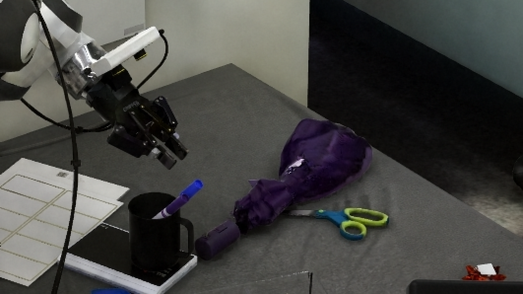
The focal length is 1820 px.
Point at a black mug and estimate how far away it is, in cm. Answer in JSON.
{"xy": [146, 240], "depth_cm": 285.3}
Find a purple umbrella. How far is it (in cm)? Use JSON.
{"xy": [316, 176], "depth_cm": 311.2}
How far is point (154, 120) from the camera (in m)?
2.853
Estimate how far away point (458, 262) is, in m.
2.977
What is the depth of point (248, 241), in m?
3.011
